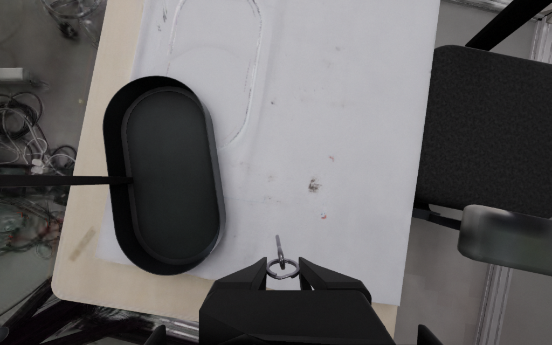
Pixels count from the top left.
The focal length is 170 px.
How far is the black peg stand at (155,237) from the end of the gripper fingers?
The gap is 239 mm.

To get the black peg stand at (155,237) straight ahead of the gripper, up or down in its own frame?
The gripper should go down.

